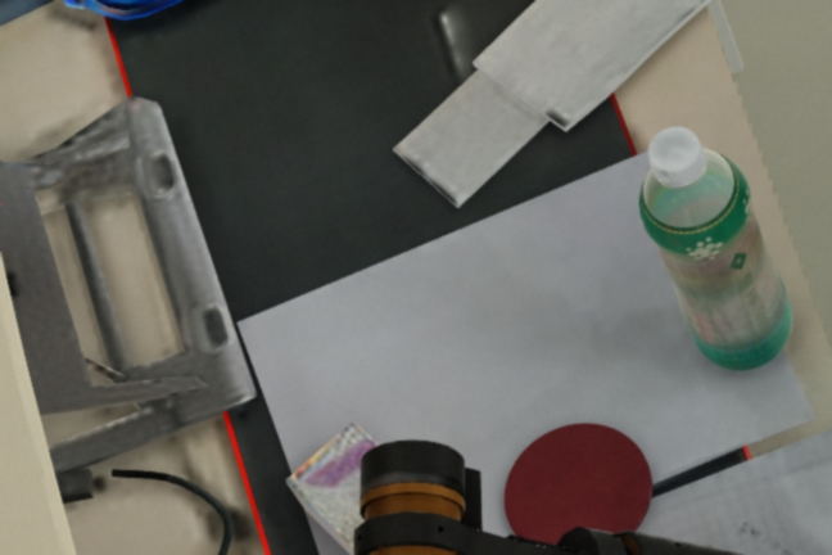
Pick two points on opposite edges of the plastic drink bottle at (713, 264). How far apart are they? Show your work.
Actual span ≈ 5.6 cm
Endpoints: (673, 281), (764, 244)
Span in pixels = √((764 − 673)² + (281 − 244)²) = 98 px
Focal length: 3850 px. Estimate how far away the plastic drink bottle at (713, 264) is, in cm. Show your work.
Distance = focal length × actual span ÷ span in pixels = 3850 × 5.6 ÷ 98 = 220.0 cm
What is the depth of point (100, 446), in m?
2.34
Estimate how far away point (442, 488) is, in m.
1.86
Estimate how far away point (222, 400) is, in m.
2.34
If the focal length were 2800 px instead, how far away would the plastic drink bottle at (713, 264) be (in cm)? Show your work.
Distance = focal length × actual span ÷ span in pixels = 2800 × 5.6 ÷ 98 = 160.0 cm
